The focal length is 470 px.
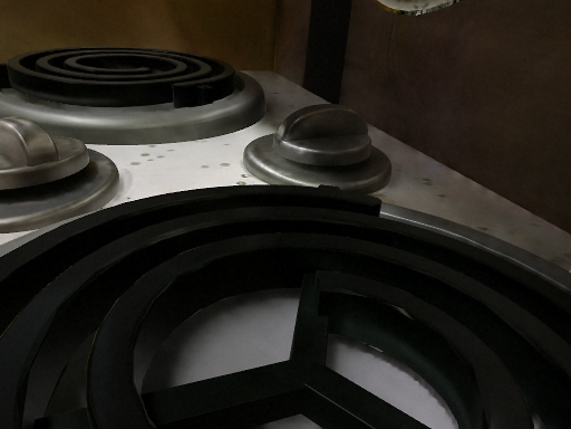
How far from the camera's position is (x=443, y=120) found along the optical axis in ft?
0.60

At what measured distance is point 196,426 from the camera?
0.06 m

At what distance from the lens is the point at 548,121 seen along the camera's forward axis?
0.14m

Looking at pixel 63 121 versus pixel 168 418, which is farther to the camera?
pixel 63 121

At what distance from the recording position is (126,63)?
24.7 centimetres

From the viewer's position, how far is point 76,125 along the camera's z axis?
0.17 metres

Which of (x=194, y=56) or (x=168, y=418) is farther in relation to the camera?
(x=194, y=56)

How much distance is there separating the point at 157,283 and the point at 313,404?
0.03 m

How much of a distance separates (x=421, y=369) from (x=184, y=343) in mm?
37

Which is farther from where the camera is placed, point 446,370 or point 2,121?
point 2,121

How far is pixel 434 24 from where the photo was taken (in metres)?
0.18

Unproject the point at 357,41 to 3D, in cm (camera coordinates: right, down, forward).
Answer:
(3.5, -8.5, 23.2)

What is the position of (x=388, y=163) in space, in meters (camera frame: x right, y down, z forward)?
(0.036, -0.018, 0.166)

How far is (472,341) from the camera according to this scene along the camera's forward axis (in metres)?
0.07

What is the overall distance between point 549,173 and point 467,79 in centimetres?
4.7

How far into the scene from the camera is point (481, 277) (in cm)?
8.5

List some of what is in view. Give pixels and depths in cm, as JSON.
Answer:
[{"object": "hob knob", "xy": [309, 124], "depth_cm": 15.9}]
